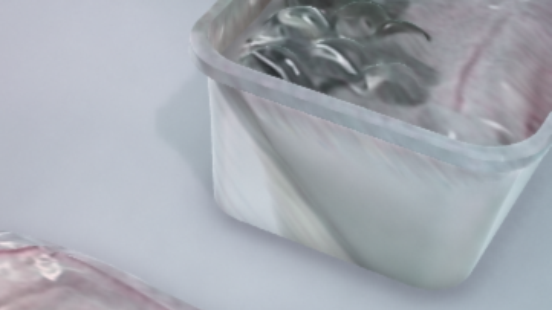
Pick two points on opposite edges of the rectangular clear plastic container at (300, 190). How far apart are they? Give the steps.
Actual size ≈ 11.0 cm
Edge pixels: (209, 92), (509, 211)
Apparent size = sqrt((509 - 209)^2 + (211 - 92)^2) = 323 px
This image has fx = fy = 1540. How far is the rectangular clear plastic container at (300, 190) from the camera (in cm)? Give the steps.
Distance from the camera = focal length * actual size / apparent size = 1540 * 11.0 / 323 = 52.4 cm
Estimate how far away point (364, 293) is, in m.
0.549
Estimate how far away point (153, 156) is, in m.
0.602
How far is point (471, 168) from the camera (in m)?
0.484
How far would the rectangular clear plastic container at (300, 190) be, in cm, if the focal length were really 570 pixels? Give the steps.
Distance from the camera = focal length * actual size / apparent size = 570 * 11.0 / 323 = 19.4 cm
